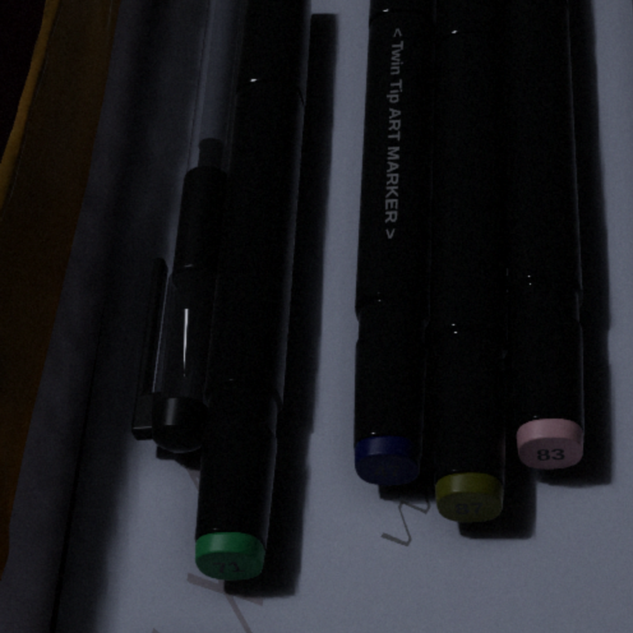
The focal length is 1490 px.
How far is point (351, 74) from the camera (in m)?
0.341
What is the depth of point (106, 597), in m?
0.275
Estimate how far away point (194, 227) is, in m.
0.306
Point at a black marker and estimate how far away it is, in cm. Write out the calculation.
Location: (285, 40)
Edges: (226, 195), (297, 200)
Size in the image = √((297 - 226)² + (200 - 195)²) = 71 px
Actual size ≈ 1.5 cm
Depth = focal length · actual size / size in the image = 1490 · 1.5 / 71 = 31.5 cm
